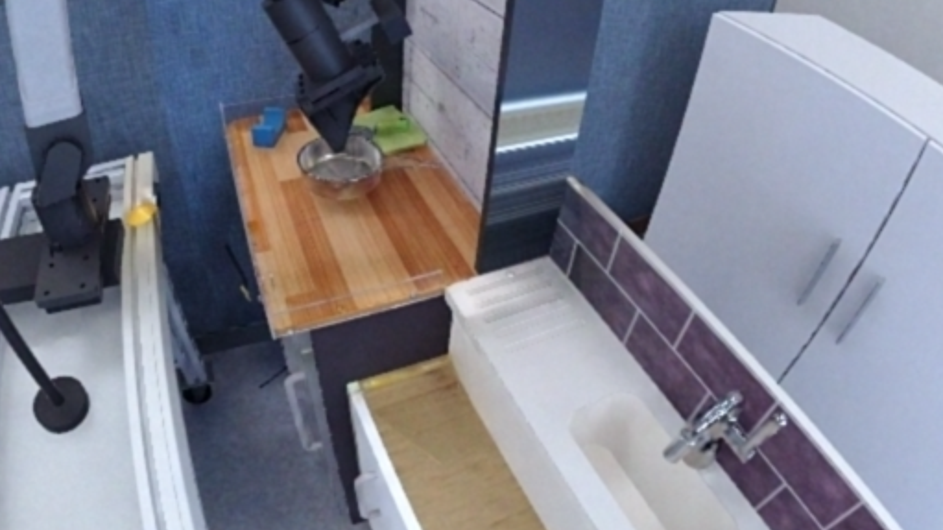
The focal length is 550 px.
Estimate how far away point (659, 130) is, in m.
1.28
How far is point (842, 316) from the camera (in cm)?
72.6
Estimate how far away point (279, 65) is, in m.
0.81
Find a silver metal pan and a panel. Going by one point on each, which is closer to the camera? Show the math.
Silver metal pan: pixel (347, 183), depth ~ 58.4 cm
Panel: pixel (299, 386), depth ~ 72.0 cm
Depths: 58.4 < 72.0
Closer to the camera: silver metal pan
